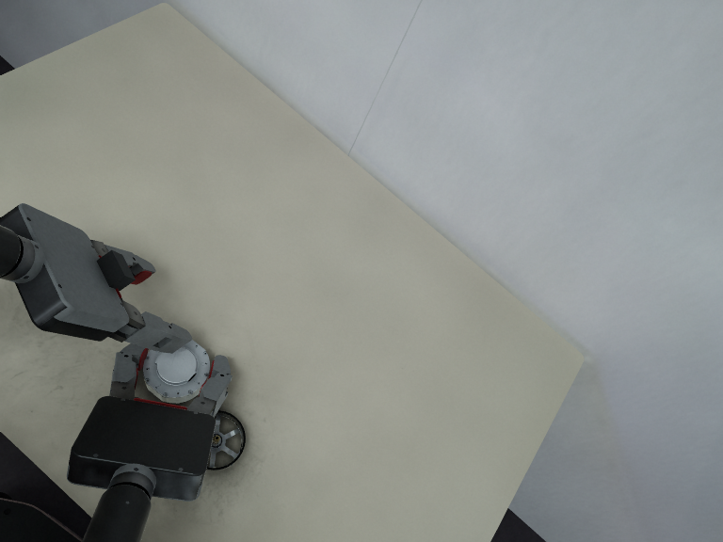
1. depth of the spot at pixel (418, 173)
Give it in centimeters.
About 111.8 cm.
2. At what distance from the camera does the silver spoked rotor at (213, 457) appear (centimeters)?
About 82.8 cm.
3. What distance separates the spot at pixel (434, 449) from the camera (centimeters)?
About 95.0 cm.
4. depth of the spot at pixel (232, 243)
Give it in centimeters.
About 100.7 cm.
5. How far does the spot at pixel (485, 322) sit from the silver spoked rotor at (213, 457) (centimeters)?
About 56.4 cm.
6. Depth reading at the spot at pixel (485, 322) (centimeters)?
About 110.4 cm.
